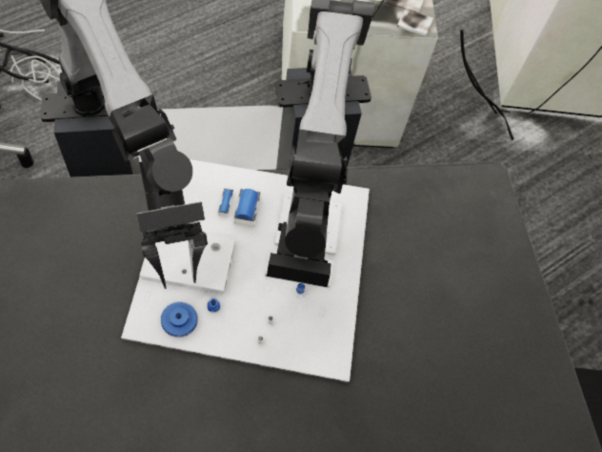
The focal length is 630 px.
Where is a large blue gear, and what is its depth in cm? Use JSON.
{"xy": [184, 323], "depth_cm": 105.8}
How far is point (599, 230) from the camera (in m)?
2.055
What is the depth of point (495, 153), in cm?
221.4
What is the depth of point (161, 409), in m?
1.008
